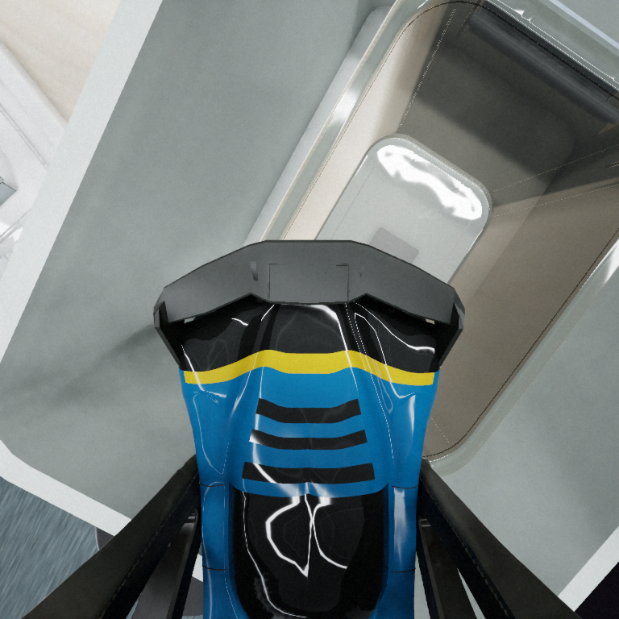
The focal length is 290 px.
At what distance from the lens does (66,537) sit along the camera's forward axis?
103.6 centimetres

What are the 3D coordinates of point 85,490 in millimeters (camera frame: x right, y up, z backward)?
(-96, -78, -127)

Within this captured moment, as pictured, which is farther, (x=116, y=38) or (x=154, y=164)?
(x=154, y=164)

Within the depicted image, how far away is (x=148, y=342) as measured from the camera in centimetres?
21.4

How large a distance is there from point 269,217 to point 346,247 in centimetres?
22.9

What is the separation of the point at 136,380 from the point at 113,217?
11.3cm

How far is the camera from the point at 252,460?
7.1 centimetres

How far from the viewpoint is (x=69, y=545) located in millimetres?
1040

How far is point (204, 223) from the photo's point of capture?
0.197 meters

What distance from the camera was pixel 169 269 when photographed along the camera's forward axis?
19.0 centimetres

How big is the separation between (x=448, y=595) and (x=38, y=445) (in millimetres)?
167

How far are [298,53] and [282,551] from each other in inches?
9.82

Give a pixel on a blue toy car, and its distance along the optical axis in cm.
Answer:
[294, 474], 7.1 cm

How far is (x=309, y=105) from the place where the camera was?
24.3 cm

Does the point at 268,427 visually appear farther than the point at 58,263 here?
No

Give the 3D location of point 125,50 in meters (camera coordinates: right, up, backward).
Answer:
(-0.063, 0.089, -0.101)

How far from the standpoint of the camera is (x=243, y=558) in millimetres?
73

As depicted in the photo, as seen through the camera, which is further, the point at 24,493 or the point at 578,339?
the point at 24,493
